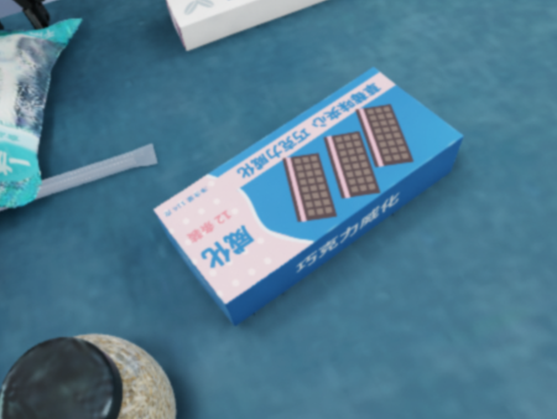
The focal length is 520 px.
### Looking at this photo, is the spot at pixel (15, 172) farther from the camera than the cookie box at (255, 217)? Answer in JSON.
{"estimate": true}

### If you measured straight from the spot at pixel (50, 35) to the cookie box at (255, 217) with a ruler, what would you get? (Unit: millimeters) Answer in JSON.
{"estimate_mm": 336}

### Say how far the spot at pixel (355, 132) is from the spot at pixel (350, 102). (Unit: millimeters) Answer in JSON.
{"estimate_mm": 31}

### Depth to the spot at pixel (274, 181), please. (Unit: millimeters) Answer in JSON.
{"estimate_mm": 385}

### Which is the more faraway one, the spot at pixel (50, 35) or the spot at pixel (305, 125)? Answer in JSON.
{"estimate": "spot at pixel (50, 35)"}

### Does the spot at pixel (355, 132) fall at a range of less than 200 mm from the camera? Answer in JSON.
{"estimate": false}

